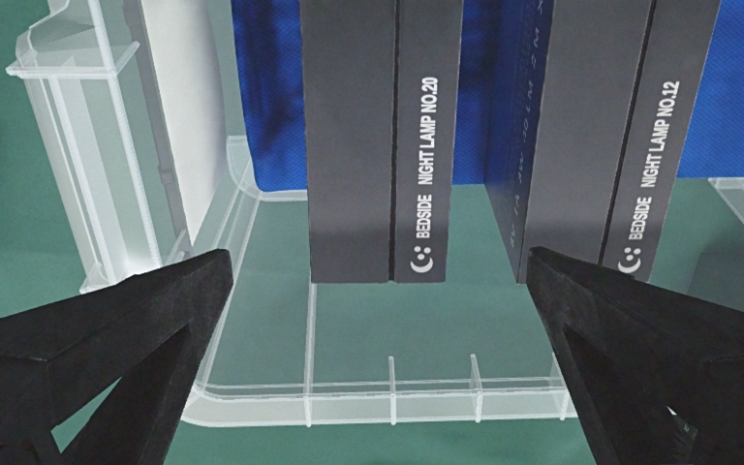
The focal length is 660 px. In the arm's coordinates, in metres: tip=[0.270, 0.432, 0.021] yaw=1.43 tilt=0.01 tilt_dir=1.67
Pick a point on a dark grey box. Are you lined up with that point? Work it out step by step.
Dark grey box: at (358, 66)
Going straight down, the gripper lands at: (372, 123)
Gap right in the image ≈ -0.004 m
Gap up in the image ≈ 0.020 m
Image right, in the arm's axes = (cos(yaw), sin(yaw)) = (cos(1.43), sin(1.43)) = (0.140, 0.990)
Image up, in the arm's axes = (-sin(yaw), cos(yaw)) = (-0.990, 0.140)
Move = gap right × image right + gap up × image up = -0.004 × (0.140, 0.990) + 0.020 × (-0.990, 0.140) = (-0.020, -0.001) m
Goal = tip + move = (0.270, 0.432) + (-0.020, -0.001) = (0.250, 0.431) m
Length of the move = √((-0.020)² + (-0.001)²) = 0.02002 m
Lined up (within 0.02 m)? 0.02002 ≥ 0.02, so no
